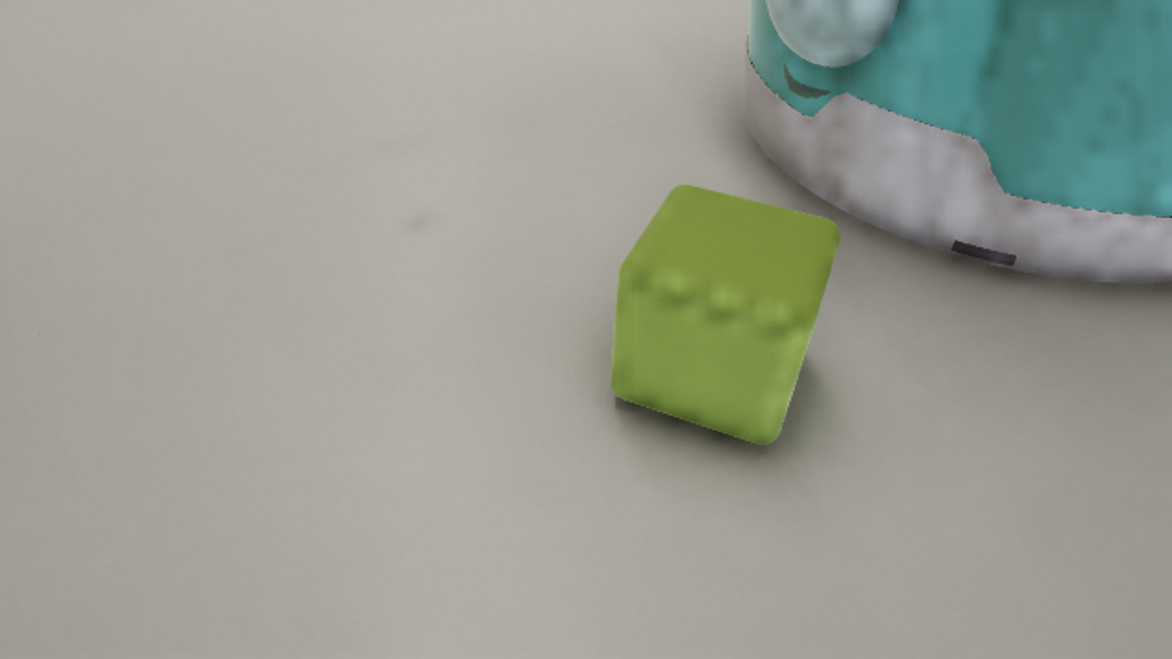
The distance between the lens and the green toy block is 9 centimetres.
